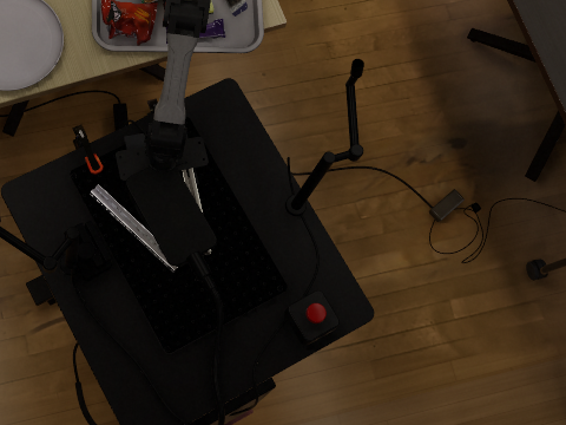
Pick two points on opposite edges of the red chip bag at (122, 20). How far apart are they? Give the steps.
True span ≈ 12.3 cm
Edge pixels: (102, 18), (153, 24)
Span in the image = sqrt((153 - 102)^2 + (24 - 18)^2) = 51 px
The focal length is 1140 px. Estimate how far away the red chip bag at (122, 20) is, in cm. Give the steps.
Distance = focal length * true span / span in the image = 1140 * 12.3 / 51 = 274.9 cm
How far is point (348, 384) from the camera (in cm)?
321.5
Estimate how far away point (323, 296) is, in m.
2.435
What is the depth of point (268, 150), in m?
2.595
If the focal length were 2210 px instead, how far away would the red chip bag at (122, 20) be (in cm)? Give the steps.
Distance = focal length * true span / span in the image = 2210 * 12.3 / 51 = 533.0 cm
